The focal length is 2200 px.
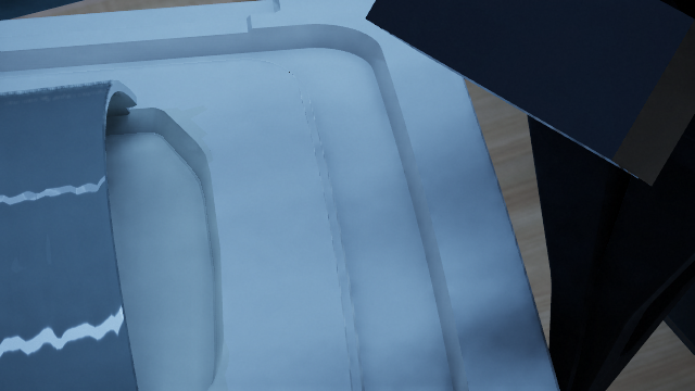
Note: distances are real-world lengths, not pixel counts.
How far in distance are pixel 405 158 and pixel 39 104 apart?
0.086 metres

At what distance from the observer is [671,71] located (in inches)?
11.75

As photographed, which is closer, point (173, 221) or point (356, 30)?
point (173, 221)

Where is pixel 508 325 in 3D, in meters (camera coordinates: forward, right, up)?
(0.407, 0.030, -0.024)

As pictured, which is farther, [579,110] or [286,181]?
[286,181]

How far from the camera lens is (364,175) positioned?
0.467 metres

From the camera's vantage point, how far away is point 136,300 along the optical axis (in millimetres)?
430

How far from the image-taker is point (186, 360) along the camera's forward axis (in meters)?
0.412

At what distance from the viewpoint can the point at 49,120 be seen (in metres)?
0.415

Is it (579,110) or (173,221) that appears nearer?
(579,110)

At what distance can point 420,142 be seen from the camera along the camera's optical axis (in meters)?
0.467

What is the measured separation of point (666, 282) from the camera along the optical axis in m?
0.393

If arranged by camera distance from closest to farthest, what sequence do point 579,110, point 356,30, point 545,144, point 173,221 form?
point 579,110 < point 545,144 < point 173,221 < point 356,30

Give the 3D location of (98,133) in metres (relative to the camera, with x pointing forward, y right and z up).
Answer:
(0.409, -0.046, 0.012)

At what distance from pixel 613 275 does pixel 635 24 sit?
0.105 m

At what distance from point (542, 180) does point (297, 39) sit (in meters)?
0.141

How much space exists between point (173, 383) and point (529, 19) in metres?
0.131

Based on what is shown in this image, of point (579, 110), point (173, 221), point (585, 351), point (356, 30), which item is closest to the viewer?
point (579, 110)

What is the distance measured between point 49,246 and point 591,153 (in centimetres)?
9.7

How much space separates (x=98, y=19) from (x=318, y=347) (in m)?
0.157

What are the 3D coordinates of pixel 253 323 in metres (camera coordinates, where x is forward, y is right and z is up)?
(0.411, -0.018, -0.024)

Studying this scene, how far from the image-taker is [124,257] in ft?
1.455

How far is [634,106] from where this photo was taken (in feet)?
0.972
